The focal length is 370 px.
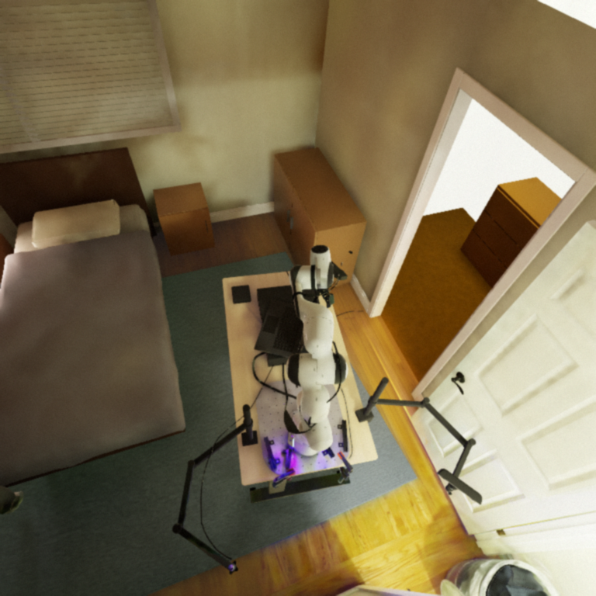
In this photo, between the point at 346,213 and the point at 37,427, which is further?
the point at 346,213

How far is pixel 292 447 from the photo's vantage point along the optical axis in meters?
1.783

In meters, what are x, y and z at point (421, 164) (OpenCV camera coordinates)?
(0.738, -0.793, 2.211)

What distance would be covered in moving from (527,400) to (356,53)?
8.095 feet

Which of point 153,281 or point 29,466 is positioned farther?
point 153,281

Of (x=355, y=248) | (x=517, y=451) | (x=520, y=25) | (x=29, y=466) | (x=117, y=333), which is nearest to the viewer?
(x=520, y=25)

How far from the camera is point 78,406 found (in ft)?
7.414

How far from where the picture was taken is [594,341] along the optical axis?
1342mm

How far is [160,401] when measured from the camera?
90.96 inches

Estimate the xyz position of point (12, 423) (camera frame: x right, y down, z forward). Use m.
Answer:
(-1.679, 0.738, 2.184)

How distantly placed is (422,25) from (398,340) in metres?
2.284

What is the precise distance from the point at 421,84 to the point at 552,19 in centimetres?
78.9

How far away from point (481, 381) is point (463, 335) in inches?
12.49

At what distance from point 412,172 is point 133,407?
226.7 centimetres

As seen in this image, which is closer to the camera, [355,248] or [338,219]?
[338,219]

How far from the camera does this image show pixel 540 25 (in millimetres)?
1386

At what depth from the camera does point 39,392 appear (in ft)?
7.555

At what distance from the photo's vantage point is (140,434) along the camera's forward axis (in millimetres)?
2284

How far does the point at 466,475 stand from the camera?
2.317 m

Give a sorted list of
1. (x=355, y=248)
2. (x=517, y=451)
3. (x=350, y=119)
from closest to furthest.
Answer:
(x=517, y=451) → (x=350, y=119) → (x=355, y=248)

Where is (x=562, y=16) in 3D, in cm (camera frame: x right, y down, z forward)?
(93.2, -99.2, 130.8)

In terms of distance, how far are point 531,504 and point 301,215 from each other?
244.0 centimetres

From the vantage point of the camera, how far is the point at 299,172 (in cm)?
335.1
